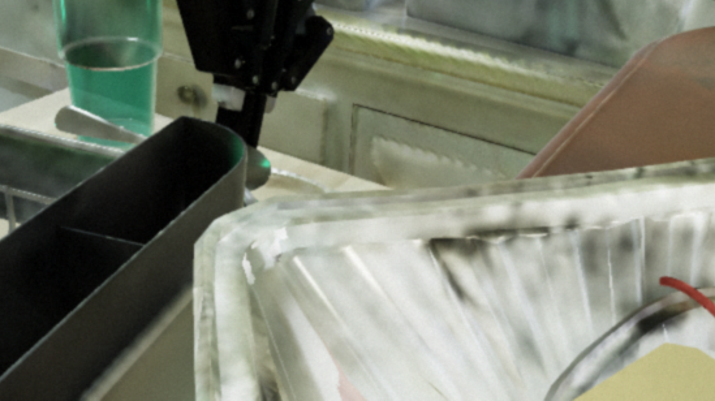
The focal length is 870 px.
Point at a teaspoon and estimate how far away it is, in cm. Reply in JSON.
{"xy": [78, 120], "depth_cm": 57.1}
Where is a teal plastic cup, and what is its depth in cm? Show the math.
Location: (123, 77)
Opposite edges: (57, 52), (162, 52)
Apparent size = 162 - 57 = 105 px
True size: about 8.2 cm
Depth = focal length * true size / apparent size = 870 * 8.2 / 105 = 67.9 cm
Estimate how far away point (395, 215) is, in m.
0.221
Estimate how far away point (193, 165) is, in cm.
45.1
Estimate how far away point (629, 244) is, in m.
0.235
